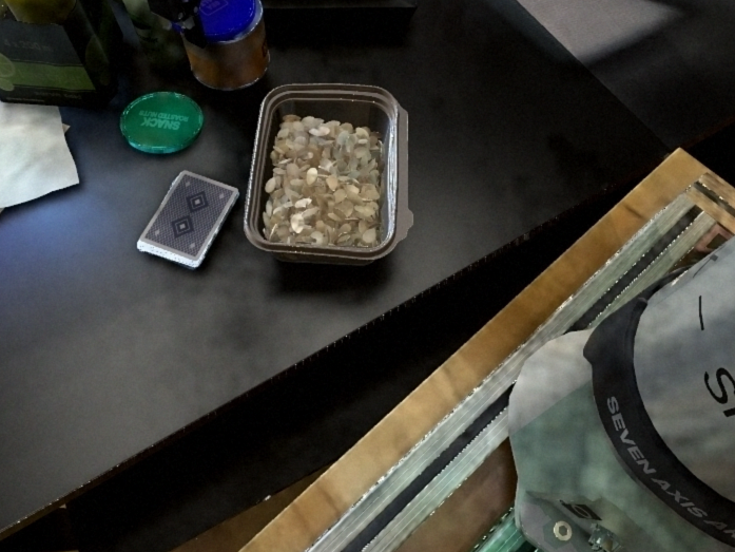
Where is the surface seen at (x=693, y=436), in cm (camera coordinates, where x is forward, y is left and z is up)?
(20.8, -12.4, -6.1)

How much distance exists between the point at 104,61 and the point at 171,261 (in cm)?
23.9

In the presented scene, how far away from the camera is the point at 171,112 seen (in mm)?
584

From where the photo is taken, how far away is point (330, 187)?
50.2cm

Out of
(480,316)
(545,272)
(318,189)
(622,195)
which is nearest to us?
(545,272)

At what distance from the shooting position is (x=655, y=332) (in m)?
0.227

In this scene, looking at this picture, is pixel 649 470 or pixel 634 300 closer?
pixel 649 470

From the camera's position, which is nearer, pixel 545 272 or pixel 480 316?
pixel 545 272

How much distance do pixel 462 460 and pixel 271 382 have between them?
0.624 feet

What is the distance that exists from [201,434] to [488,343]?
18.39 inches

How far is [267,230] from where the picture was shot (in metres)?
0.491

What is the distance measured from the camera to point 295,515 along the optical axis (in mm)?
386

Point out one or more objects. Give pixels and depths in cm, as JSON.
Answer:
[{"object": "green cardboard bottle caddy", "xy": [56, 74], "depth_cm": 54.1}, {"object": "black tray", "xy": [331, 13], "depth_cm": 62.3}, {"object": "blue lidded canister", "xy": [221, 67], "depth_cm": 53.5}]

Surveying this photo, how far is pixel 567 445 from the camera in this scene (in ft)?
0.958

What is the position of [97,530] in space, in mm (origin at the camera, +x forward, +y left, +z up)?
(680, 346, -326)

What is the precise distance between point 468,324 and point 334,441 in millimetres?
266

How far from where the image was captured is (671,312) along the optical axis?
0.219 metres

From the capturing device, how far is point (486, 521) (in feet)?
1.284
